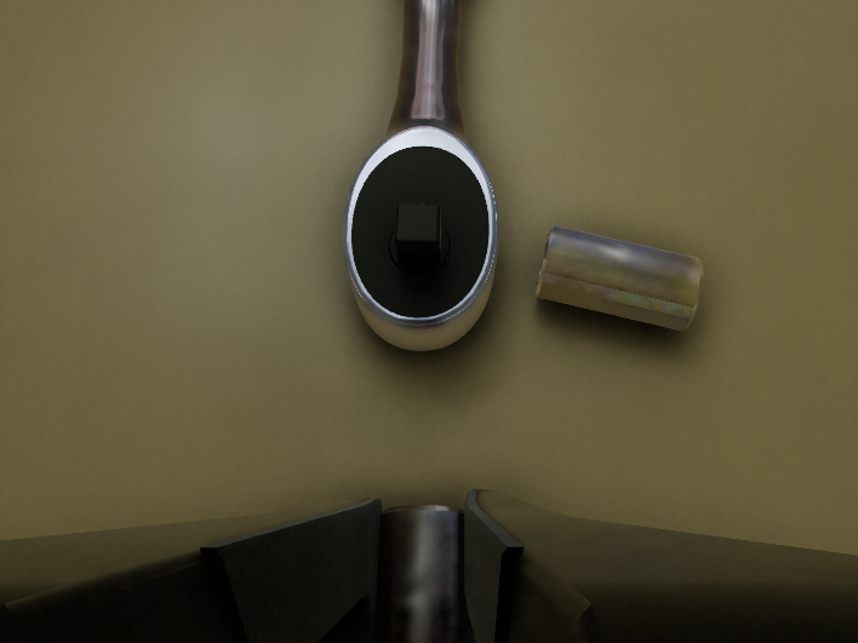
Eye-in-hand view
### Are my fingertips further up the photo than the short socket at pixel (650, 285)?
No.

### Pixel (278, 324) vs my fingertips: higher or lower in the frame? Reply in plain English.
Pixel (278, 324) is higher in the frame.

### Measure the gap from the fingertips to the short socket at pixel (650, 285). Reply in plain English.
That's about 4.8 cm.

